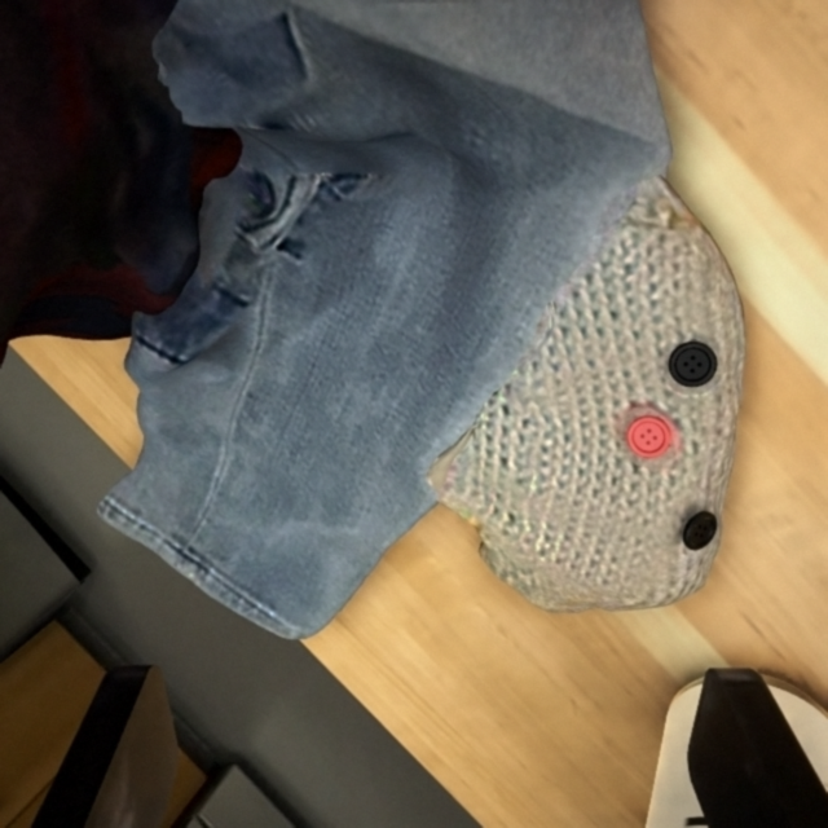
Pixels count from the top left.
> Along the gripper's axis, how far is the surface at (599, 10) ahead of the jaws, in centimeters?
About 14.5cm.
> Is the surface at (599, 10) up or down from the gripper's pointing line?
Up.
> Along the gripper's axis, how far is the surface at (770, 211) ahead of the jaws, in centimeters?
About 15.6cm.
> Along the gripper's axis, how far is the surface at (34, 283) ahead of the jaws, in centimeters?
About 11.8cm.
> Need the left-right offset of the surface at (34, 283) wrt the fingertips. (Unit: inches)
Left by 4.3in.
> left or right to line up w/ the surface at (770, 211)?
Right.
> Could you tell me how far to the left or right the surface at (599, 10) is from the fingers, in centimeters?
Right by 4.8cm.
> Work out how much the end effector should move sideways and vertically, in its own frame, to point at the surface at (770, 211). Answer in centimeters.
Right by 11.1cm, up by 3.8cm.
